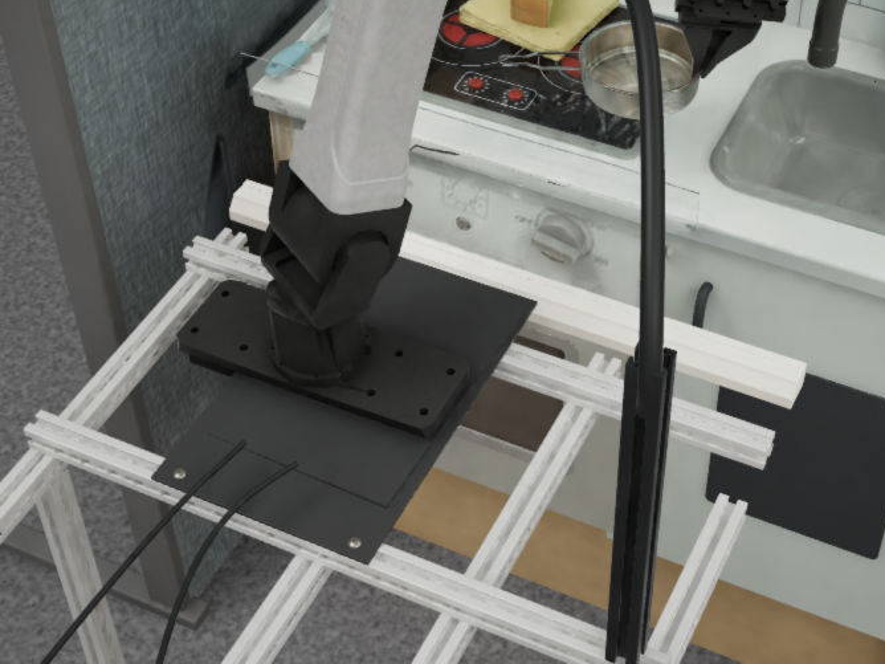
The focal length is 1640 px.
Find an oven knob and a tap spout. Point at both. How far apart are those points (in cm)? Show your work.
Oven knob: pixel (550, 240), depth ≈ 132.8 cm
Tap spout: pixel (826, 40), depth ≈ 126.3 cm
Difference across the image ≈ 26.0 cm
Depth difference = 132.8 − 126.3 = 6.5 cm
Distance = √(difference across the image² + depth difference²) = √(26.0² + 6.5²) = 26.8 cm
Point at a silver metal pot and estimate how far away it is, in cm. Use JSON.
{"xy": [618, 65], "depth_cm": 129.7}
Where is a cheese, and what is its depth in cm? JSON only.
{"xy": [526, 4], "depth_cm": 141.1}
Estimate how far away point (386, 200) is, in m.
1.034
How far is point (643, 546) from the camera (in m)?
0.887
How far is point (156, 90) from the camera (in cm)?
139.6
